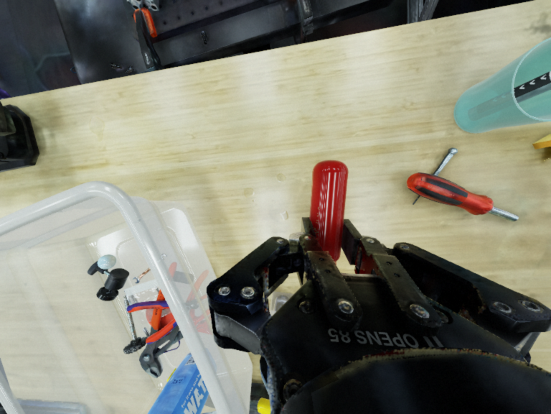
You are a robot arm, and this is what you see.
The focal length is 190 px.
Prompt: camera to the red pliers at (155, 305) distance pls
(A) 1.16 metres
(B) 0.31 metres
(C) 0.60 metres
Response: B

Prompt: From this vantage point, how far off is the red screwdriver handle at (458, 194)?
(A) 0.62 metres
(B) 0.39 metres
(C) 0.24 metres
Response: C

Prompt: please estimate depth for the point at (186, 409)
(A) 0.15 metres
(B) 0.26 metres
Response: B

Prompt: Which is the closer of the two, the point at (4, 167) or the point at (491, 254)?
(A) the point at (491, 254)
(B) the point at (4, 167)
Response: A

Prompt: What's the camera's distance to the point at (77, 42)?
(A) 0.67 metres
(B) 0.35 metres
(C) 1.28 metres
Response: B

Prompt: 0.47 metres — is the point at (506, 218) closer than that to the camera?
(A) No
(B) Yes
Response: B

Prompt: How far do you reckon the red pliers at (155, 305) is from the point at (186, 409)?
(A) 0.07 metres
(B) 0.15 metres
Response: B

